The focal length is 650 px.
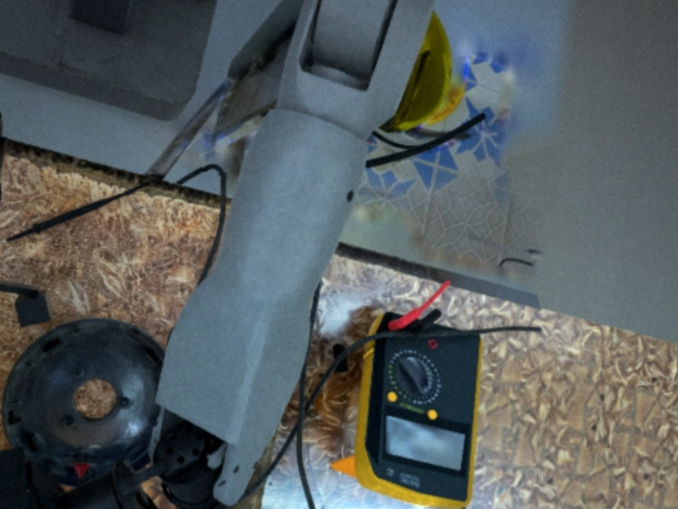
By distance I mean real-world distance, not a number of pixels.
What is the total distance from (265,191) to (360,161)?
0.290 ft

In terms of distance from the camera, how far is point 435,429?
27.05 inches

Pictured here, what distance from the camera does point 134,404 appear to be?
68.6 centimetres

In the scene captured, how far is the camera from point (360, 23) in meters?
0.54

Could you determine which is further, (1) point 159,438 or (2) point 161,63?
(2) point 161,63

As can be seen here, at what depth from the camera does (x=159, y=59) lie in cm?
153.9

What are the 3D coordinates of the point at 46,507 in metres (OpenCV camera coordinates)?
(-0.226, 0.196, 0.510)

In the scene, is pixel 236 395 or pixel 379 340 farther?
pixel 379 340

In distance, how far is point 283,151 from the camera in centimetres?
53.7

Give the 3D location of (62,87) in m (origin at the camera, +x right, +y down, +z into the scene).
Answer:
(-0.683, -0.412, 1.595)

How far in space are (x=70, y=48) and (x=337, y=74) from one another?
1.14 m

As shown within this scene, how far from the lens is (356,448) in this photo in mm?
654

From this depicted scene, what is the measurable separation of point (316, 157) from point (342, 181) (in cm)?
3.1

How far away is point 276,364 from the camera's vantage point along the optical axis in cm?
55.2

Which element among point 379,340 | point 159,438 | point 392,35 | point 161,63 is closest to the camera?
point 392,35

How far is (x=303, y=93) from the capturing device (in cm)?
54.8

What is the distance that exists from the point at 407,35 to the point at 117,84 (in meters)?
1.13
